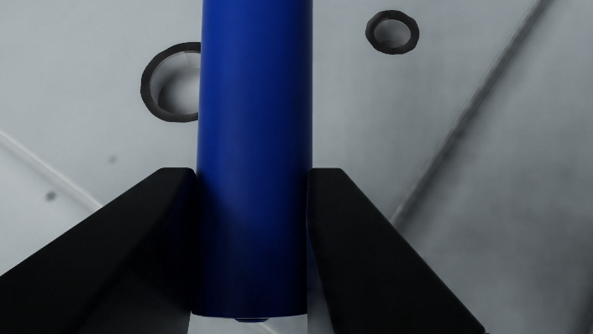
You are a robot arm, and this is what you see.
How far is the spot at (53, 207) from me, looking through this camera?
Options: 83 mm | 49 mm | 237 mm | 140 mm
140 mm
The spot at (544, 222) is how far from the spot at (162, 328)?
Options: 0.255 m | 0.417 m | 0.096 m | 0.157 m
0.096 m
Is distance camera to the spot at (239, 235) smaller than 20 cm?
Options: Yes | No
Yes
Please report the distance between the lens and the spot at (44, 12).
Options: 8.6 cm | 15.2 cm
15.2 cm
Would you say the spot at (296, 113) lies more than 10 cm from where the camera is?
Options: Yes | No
No
